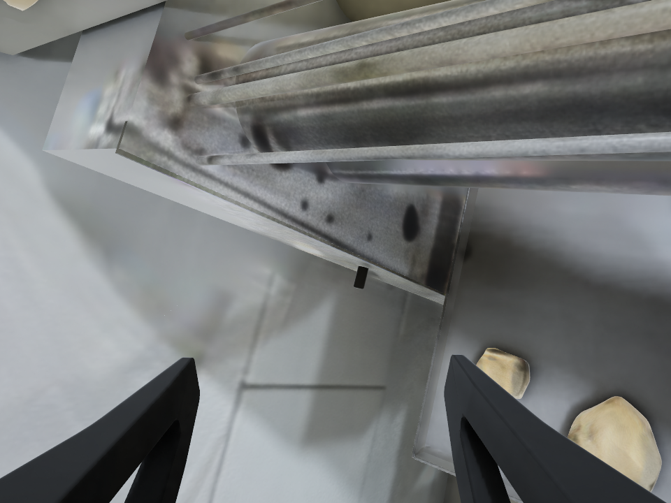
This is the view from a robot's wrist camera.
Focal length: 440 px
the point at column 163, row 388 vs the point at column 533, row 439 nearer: point at column 533, row 439
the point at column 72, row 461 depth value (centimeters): 6.8
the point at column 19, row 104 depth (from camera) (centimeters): 28.8
